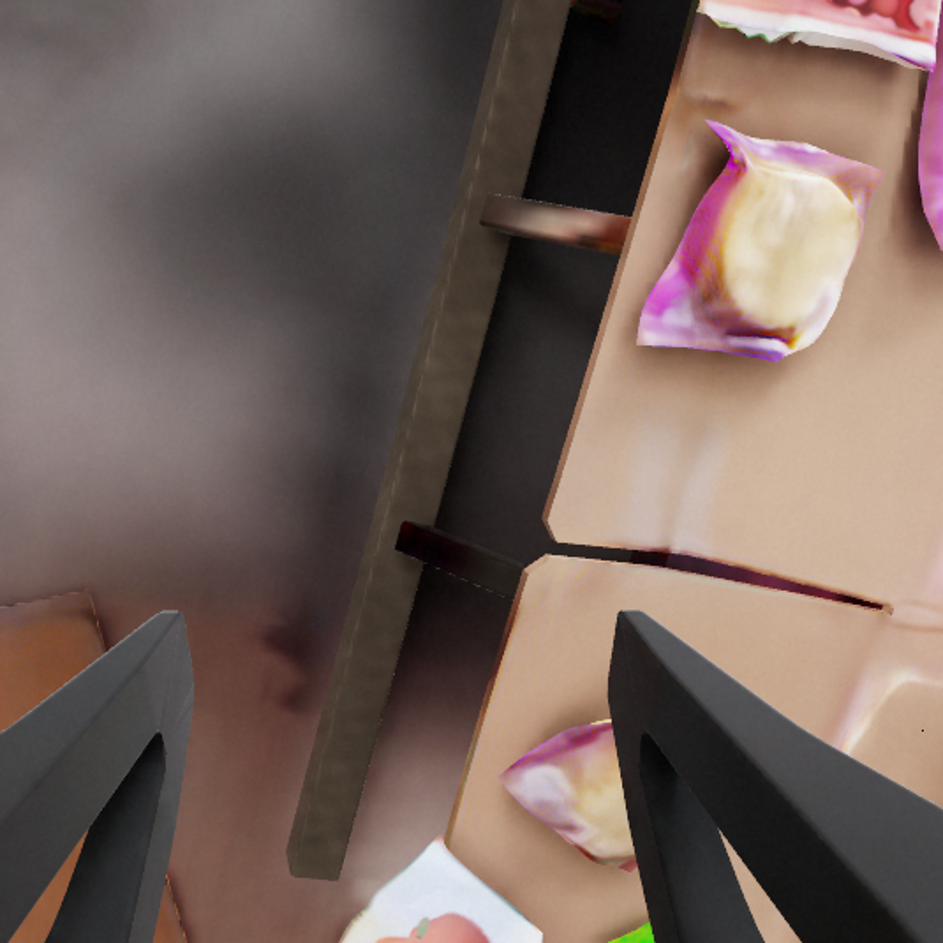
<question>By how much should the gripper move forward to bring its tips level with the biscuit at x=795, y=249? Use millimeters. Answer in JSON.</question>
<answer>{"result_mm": 134}</answer>
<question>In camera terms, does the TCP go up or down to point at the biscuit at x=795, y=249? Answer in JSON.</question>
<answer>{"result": "up"}</answer>
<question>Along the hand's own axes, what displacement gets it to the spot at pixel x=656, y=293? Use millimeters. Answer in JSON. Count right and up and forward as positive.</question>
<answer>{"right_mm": 68, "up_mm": 0, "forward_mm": 134}</answer>
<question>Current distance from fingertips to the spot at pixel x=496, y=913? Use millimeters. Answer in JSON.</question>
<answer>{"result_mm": 179}</answer>
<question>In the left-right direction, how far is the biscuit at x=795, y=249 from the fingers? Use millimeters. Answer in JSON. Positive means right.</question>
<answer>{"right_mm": 101}</answer>
